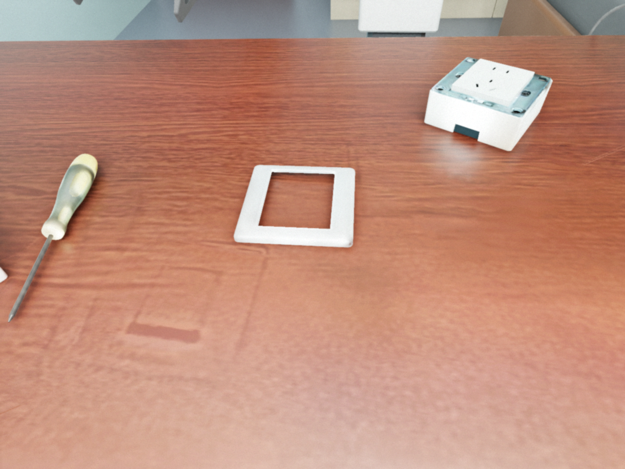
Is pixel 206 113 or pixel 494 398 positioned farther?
pixel 206 113

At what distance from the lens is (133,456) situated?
0.670ft

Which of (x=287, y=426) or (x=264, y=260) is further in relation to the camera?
(x=264, y=260)

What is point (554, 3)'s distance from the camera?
153.5cm

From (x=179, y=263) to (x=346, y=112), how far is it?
0.24 metres

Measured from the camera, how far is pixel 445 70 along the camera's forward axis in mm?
483

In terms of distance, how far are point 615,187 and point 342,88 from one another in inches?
10.87

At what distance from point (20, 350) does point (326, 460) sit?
19.2 cm

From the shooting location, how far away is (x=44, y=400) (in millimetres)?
225

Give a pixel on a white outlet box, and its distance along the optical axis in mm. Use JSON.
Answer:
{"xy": [492, 114], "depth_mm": 357}

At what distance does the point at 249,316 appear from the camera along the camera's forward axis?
0.847ft

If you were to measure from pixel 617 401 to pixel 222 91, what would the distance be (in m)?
0.44

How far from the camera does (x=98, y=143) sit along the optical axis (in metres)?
0.40

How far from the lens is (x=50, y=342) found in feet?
0.82

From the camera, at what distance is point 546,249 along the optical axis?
289 mm

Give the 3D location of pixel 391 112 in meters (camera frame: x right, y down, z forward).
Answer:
(0.081, -0.125, 0.422)

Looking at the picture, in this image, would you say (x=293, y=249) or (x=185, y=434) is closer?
(x=185, y=434)

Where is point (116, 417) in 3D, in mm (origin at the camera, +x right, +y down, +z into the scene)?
(-104, 97, 218)
